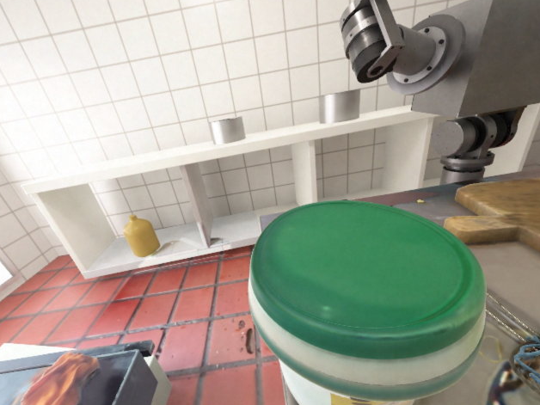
Need the farther of the orange rag @ (x=45, y=393) and the white tub @ (x=387, y=389) from the camera.
the orange rag

Is the spot at pixel (x=439, y=47) farther from the camera than the spot at pixel (x=266, y=232)?
yes

What's the camera depth reading for the spot at pixel (x=342, y=188)? (Unit: centimeters)
223 cm

Please identify which of the spot at pixel (x=449, y=276) and the spot at pixel (x=314, y=98) is nearest the camera.
the spot at pixel (x=449, y=276)

What's the depth to the spot at pixel (x=183, y=283)? (Unit: centimeters)
155 cm

Guess how far the spot at pixel (x=444, y=43) is from the lens. (Unit: centimeters)
50 cm

Tell me how far it is between the white tub @ (x=387, y=389) and the orange rag @ (x=45, y=393). (Unit: centimeters)
75 cm

